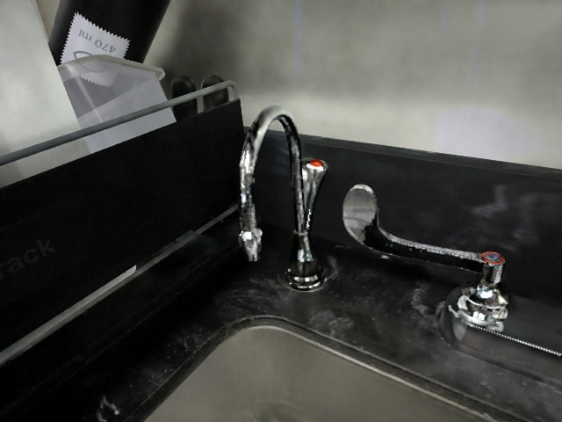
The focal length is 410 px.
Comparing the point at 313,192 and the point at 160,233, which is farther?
the point at 313,192

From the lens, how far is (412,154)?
13.01 inches

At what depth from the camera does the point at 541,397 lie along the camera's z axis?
249 millimetres

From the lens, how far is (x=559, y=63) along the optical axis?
0.261m

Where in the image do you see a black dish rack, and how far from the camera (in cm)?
(110,200), 24.7 cm

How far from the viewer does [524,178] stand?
11.28 inches

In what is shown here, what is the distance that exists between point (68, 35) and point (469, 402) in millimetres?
390

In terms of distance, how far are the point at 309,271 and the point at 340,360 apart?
0.247 ft

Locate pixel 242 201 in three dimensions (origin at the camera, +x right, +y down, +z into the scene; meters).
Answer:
(-0.021, -0.005, 0.228)

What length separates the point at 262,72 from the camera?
0.389 meters

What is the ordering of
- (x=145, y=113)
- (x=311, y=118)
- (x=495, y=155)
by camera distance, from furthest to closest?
(x=311, y=118)
(x=495, y=155)
(x=145, y=113)

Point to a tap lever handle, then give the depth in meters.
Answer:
(369, 223), 0.282 meters

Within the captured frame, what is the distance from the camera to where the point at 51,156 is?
0.227 meters

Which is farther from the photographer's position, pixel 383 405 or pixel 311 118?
pixel 311 118

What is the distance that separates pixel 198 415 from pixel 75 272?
16.8 cm

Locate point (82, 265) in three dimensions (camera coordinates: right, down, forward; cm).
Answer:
(-11.7, 3.2, 24.2)

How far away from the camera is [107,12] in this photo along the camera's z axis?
308 millimetres

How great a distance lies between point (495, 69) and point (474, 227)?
119mm

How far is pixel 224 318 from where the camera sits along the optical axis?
32.9 centimetres
